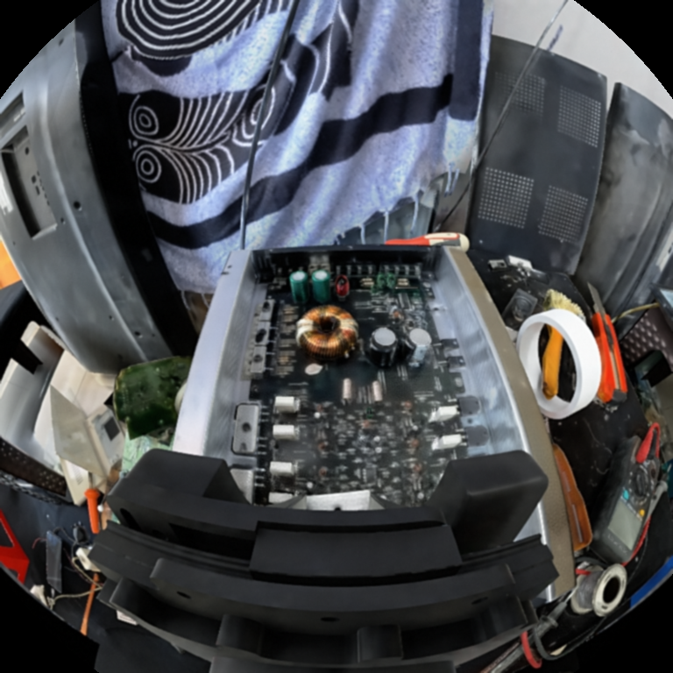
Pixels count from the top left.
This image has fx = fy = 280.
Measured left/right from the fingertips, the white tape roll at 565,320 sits 17 cm to the right.
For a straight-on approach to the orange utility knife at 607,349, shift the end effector 31 cm to the right and 5 cm up.
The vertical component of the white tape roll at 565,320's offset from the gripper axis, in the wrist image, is 9 cm up.
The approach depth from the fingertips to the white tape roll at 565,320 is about 5 cm.
